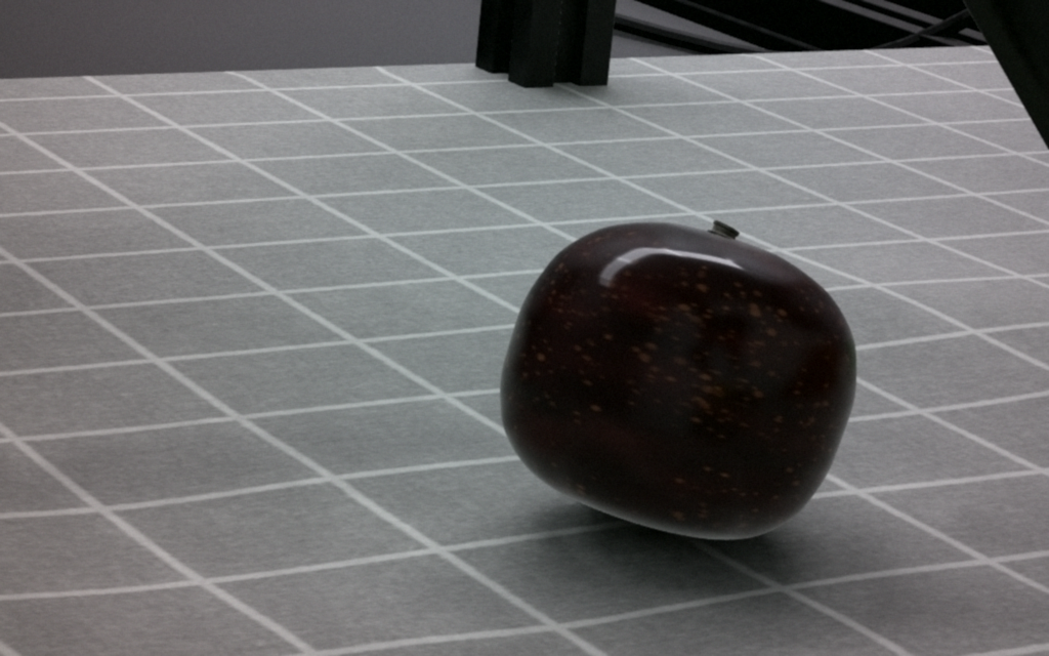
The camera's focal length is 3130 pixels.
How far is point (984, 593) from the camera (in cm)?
55.5
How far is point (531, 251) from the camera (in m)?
0.754
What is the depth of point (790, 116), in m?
0.933
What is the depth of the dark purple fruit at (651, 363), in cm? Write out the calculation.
Physical span ≈ 6.1 cm
Opposite edges: (517, 318), (845, 428)
Apparent span = √((845 − 517)² + (428 − 318)²) = 346 px
Depth = focal length × physical span ÷ apparent span = 3130 × 6.1 ÷ 346 = 55.2 cm
